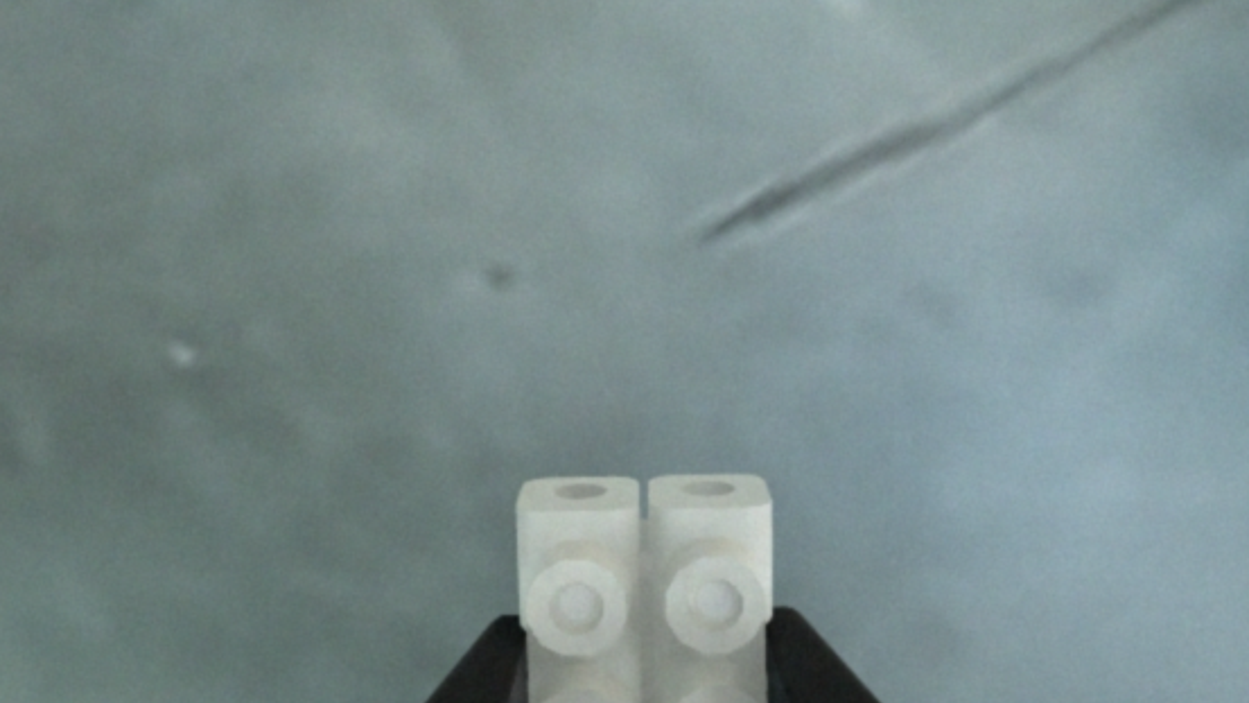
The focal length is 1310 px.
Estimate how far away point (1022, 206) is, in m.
0.15
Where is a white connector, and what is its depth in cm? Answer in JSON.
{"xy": [676, 677], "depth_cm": 10.6}
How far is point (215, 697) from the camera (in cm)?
16.3
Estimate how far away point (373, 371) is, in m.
0.16
